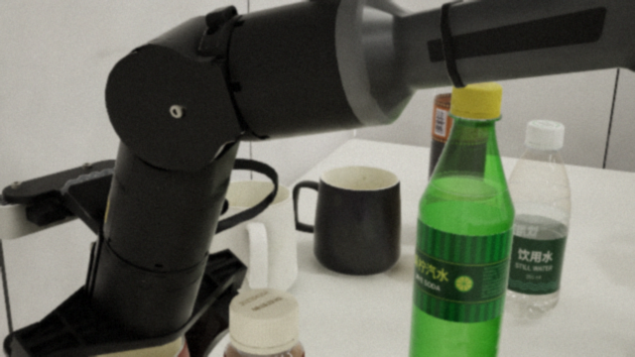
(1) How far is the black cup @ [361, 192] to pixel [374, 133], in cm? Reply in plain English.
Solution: approx 54.3 centimetres
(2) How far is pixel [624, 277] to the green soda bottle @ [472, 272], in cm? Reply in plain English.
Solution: approx 38.2 centimetres
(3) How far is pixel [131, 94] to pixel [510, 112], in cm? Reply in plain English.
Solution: approx 96.5 centimetres
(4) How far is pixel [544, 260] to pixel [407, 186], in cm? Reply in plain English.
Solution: approx 38.6 centimetres
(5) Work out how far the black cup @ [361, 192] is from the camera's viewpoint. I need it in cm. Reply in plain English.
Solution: I'd say 73.6 centimetres.
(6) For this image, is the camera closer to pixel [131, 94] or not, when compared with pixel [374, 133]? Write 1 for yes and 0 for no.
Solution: 1
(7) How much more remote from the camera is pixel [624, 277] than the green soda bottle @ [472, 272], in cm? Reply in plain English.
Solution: Just about 31.0 centimetres.
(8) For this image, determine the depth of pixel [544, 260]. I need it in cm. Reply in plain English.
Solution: 65.6 centimetres, roughly.
